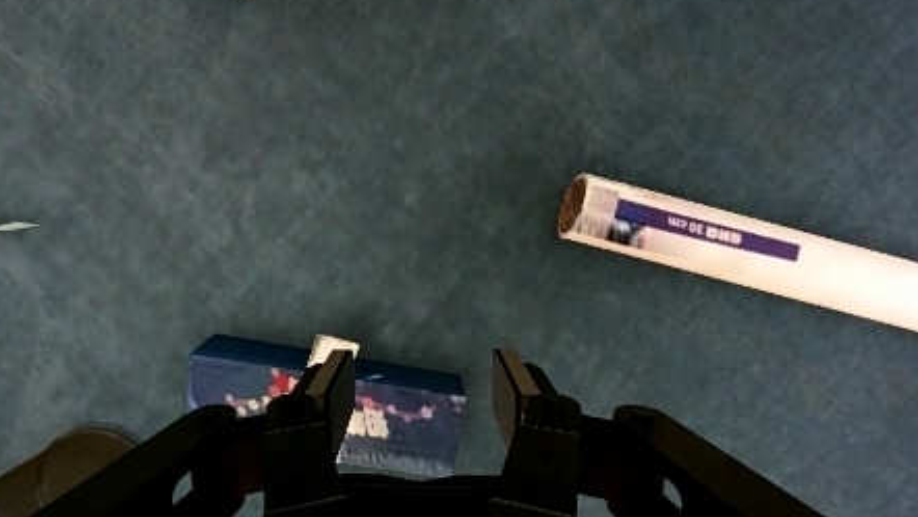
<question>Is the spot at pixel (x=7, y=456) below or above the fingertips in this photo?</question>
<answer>The spot at pixel (x=7, y=456) appears below the fingertips in the photo.</answer>
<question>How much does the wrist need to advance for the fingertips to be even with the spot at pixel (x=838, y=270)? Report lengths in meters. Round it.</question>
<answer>The spot at pixel (x=838, y=270) is 0.10 meters ahead.</answer>
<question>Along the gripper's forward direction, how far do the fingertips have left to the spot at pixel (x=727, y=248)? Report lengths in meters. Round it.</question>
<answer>Around 0.10 meters to go.</answer>
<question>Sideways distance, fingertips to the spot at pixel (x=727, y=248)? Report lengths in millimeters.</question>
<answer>161 millimeters right or so.</answer>
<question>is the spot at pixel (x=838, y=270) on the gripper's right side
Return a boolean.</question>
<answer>true</answer>
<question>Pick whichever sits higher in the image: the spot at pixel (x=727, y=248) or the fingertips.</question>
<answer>In the image, the spot at pixel (x=727, y=248) appears higher than the fingertips.</answer>
